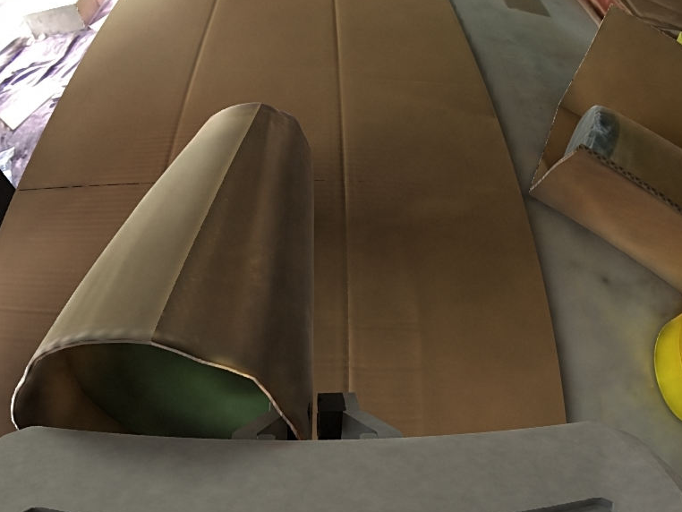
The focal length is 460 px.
Input: So how far away from us is the open brown cardboard box @ (x=642, y=67) in this picture in inches? Leave out the unit.
Output: 17.5
Input: What is the distance between the camera and the spot at pixel (x=228, y=178) in inches? Leave out the unit.
Output: 8.8
Input: Estimate the distance between the camera and the large brown cardboard sheet @ (x=414, y=92). [inches] Leave out the unit.
Output: 22.2
Input: distance camera the spot at pixel (x=74, y=149)
[inches] Leave out the unit.
Output: 19.3
